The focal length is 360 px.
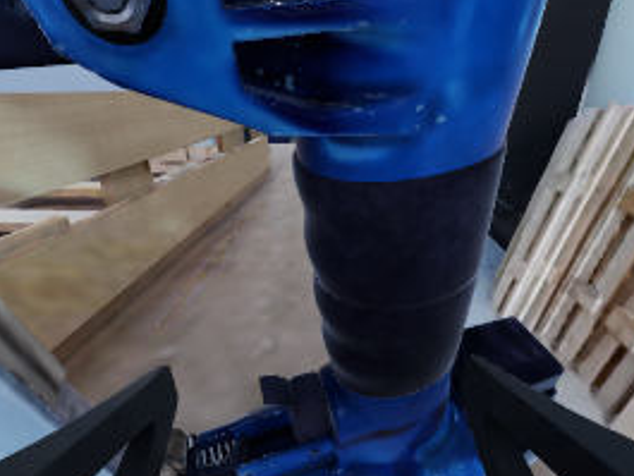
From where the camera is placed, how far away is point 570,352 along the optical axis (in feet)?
4.822

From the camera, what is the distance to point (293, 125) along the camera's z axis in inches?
2.50

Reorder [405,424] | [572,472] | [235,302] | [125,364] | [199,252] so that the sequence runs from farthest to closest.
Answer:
[199,252]
[235,302]
[125,364]
[405,424]
[572,472]

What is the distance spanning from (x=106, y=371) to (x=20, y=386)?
10.16 inches

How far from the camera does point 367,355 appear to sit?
0.361 feet

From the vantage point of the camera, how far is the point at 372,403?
129 millimetres

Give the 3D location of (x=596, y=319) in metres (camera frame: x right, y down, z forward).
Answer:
(1.088, 0.328, 1.355)

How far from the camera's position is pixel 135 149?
1.376 ft

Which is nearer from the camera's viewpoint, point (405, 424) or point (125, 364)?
point (405, 424)

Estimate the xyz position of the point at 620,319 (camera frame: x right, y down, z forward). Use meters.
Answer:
(1.058, 0.294, 1.213)

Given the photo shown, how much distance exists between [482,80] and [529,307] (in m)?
1.924

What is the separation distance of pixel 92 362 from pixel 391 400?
313 millimetres

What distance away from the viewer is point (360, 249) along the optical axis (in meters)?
0.086

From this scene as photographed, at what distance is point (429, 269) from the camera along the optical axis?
0.089m

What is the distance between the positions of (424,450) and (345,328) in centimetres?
8.6

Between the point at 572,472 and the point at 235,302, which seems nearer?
the point at 572,472

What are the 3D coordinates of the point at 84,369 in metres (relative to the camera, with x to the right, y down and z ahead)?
(-0.209, 0.122, 0.317)

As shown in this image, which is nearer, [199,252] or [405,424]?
[405,424]

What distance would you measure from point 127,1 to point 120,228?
1.317 ft

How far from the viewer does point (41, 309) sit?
296 mm

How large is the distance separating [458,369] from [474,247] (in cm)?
9.5

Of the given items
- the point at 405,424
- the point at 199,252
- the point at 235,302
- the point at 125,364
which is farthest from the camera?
the point at 199,252

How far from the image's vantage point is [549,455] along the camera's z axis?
0.211 ft
